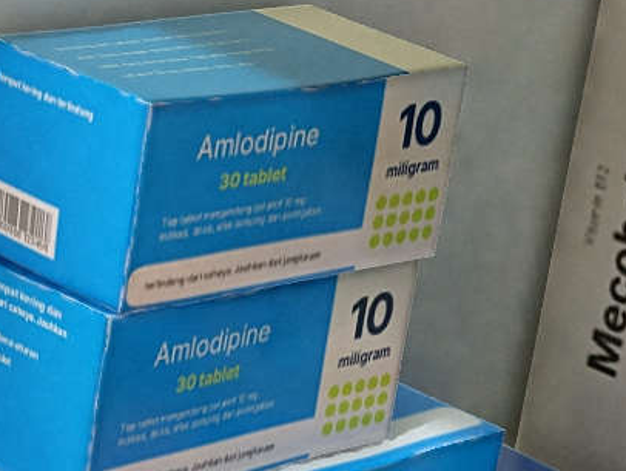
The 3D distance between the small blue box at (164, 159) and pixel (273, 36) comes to 0.06 m.
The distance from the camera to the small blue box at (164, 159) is 0.54 m.
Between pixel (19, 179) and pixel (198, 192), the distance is 0.03 m.
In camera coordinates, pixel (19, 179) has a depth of 0.56 m.
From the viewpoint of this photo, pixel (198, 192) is 0.55 m away.
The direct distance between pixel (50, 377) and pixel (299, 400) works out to 0.06 m.
